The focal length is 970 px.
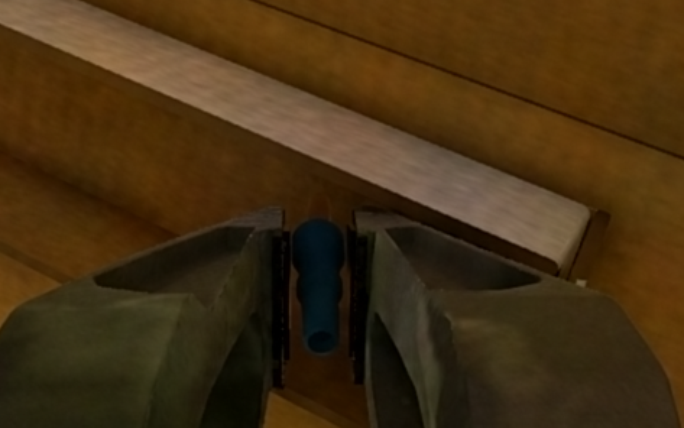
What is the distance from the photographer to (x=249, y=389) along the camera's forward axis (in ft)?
0.434

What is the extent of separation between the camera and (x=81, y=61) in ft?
0.523

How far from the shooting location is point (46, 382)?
8.6 centimetres

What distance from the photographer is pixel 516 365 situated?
85 millimetres

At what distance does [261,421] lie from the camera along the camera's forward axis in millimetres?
132

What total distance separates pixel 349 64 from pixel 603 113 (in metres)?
0.045

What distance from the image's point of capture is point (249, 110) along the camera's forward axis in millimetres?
158

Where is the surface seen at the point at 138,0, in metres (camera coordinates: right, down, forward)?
(-0.039, -0.041, 0.185)

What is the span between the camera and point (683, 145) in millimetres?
151

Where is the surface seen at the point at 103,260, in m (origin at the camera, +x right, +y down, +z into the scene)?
(-0.045, 0.009, 0.183)

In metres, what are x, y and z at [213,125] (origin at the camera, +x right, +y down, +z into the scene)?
(-0.020, -0.014, 0.153)

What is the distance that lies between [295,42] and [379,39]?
17 mm

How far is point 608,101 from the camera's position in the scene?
0.152 metres

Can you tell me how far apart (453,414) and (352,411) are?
0.261ft

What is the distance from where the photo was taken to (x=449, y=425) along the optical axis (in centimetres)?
8.5
